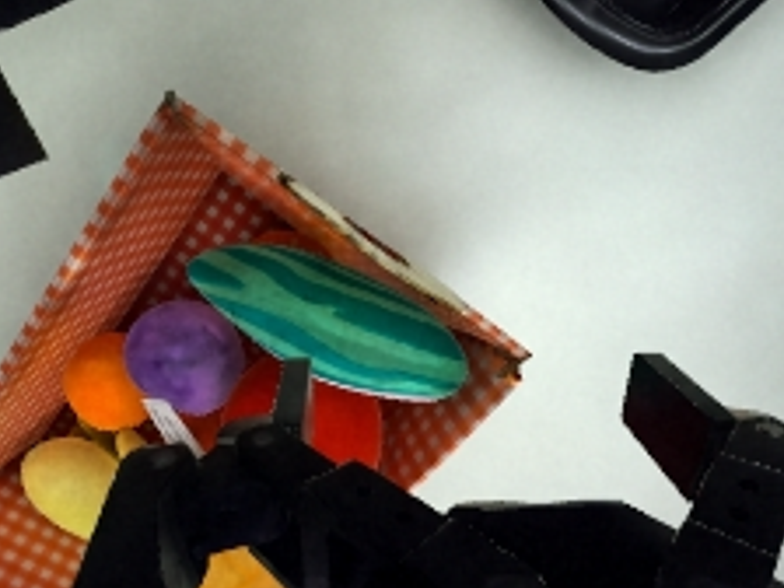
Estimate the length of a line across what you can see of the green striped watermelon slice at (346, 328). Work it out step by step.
Physical size: about 12.8 cm
Opposite edges: (200, 255), (461, 386)
Size in the image = sqrt((461 - 200)^2 + (386 - 255)^2) = 292 px
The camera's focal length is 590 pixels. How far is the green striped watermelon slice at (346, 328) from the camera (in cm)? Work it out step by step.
Depth = focal length * physical size / size in the image = 590 * 12.8 / 292 = 25.9 cm
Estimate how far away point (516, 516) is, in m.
0.099
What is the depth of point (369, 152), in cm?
31.4
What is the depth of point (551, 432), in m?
0.390
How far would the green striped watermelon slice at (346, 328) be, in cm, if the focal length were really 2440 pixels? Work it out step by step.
Depth = focal length * physical size / size in the image = 2440 * 12.8 / 292 = 107.0 cm
